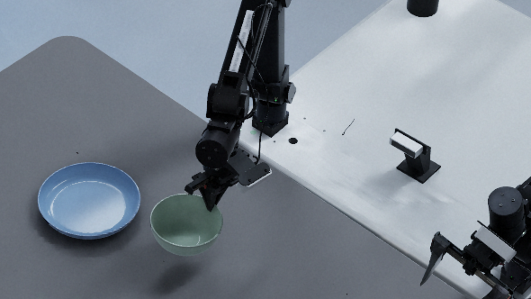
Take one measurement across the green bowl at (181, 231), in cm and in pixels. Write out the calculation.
Actual span ~ 13.3 cm
Endpoints: (150, 224), (222, 224)
Span in the image = 222 - 150 = 72 px
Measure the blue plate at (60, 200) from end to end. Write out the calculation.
Actual span ~ 19.6 cm
Endpoints: (37, 200), (140, 200)
Span in the image = 140 - 37 = 103 px
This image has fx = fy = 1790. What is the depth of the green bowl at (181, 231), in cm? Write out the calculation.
Depth = focal length * actual span / span in the image = 1790 * 13.3 / 72 = 330.7 cm
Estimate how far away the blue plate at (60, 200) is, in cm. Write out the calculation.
Depth = focal length * actual span / span in the image = 1790 * 19.6 / 103 = 340.6 cm
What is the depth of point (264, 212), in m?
3.45
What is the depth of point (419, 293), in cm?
331.2
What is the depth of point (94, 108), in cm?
364.5
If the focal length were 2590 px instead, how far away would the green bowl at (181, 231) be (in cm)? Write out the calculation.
Depth = focal length * actual span / span in the image = 2590 * 13.3 / 72 = 478.4 cm
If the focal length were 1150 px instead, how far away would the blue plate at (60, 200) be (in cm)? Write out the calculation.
Depth = focal length * actual span / span in the image = 1150 * 19.6 / 103 = 218.8 cm
